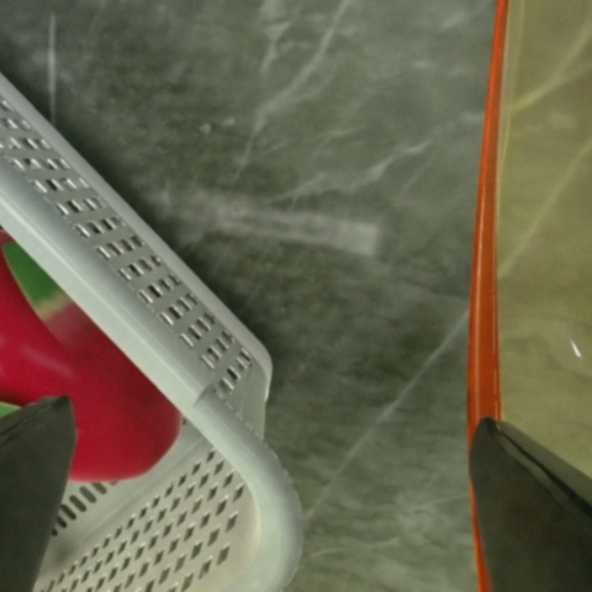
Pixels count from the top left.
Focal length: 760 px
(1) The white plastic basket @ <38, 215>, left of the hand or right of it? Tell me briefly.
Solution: Going by the photo, left.
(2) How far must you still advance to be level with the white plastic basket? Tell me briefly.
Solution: About 7.5 centimetres, forward only.
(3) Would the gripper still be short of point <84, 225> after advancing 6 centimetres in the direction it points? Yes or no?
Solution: Yes.
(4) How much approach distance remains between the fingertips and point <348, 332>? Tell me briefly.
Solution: 12.2 centimetres in the pointing direction.
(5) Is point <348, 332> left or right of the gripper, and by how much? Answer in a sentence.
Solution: My estimate is 2.0 centimetres right.
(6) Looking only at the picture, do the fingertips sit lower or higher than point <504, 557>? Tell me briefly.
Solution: The fingertips are higher in the picture.
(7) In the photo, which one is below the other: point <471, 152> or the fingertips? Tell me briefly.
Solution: The fingertips appear below point <471, 152> in the photo.
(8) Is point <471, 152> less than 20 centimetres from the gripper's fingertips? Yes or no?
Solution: Yes.
